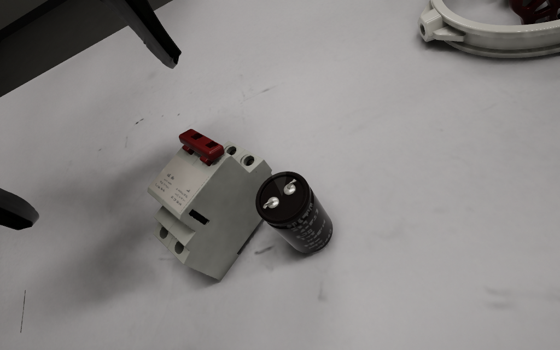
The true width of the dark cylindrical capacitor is 1.1 inches.
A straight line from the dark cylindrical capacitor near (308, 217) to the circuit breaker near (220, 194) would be 1.9 inches long.
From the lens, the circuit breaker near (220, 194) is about 6.6 inches away.
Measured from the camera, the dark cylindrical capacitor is 6.1 inches away.
